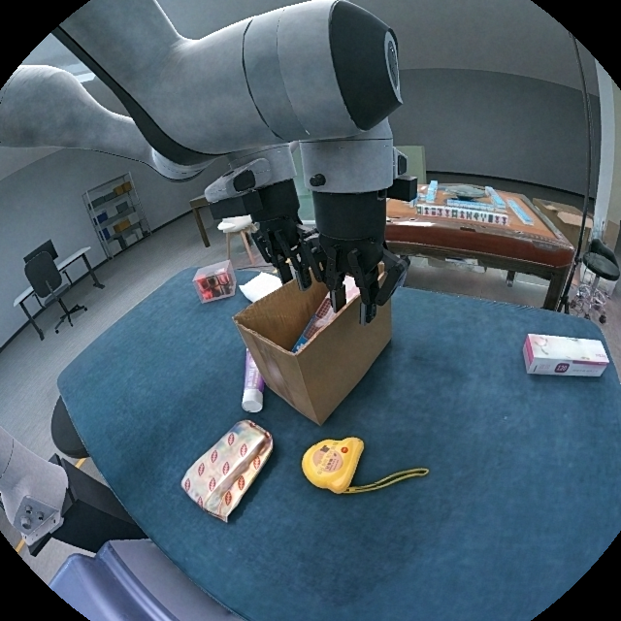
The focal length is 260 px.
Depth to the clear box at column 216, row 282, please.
70.8 cm
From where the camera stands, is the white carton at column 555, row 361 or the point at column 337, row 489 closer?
The point at column 337, row 489
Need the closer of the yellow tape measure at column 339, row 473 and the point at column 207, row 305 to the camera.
The yellow tape measure at column 339, row 473
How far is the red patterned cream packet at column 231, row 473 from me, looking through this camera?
29.2 cm
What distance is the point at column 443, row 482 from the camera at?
25.9 cm
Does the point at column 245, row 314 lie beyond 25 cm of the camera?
Yes
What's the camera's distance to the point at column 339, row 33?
6.8 cm
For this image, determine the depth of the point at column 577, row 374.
29.7 cm
